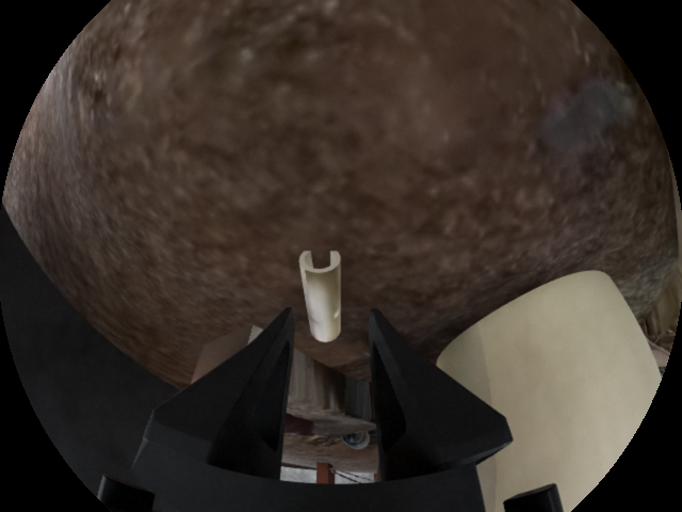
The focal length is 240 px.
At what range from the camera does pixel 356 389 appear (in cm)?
18.8

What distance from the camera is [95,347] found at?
0.350 ft

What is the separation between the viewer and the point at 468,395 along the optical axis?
0.147ft

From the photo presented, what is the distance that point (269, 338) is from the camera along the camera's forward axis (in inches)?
2.91

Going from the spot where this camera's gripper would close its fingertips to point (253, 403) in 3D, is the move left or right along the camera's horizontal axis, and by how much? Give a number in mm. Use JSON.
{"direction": "left", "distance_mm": 19}

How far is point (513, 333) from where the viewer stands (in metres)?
0.12

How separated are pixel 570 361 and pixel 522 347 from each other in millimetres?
36

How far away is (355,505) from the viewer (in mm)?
24

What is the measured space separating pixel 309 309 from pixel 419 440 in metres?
0.08

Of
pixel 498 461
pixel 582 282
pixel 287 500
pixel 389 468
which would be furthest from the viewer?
pixel 582 282

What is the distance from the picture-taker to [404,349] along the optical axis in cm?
6.9

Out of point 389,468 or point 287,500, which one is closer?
point 287,500

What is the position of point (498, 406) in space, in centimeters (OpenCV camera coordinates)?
(9.7, 9.3, 10.3)

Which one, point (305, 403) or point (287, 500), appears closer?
point (287, 500)

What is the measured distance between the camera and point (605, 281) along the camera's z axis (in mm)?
100

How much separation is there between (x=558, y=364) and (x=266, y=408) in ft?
0.52

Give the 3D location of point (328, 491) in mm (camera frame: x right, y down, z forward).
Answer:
(-2, 39, 26)

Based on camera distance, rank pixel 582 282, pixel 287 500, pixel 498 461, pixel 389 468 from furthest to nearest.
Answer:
pixel 582 282 > pixel 498 461 > pixel 389 468 > pixel 287 500

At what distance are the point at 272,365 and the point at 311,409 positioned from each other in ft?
0.37

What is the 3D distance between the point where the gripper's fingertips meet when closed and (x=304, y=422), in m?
0.13

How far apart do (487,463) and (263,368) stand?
14.5 cm

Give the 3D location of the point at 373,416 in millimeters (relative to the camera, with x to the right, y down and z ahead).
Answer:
(30, 149, 184)

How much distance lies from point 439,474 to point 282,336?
0.07m

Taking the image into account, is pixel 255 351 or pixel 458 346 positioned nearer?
pixel 255 351

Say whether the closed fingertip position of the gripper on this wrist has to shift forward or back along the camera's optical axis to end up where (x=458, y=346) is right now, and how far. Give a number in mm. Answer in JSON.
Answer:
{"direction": "forward", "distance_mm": 58}

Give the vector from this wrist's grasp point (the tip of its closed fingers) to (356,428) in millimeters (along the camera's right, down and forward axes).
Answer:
(20, 147, 89)

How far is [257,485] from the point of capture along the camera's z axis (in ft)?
0.08
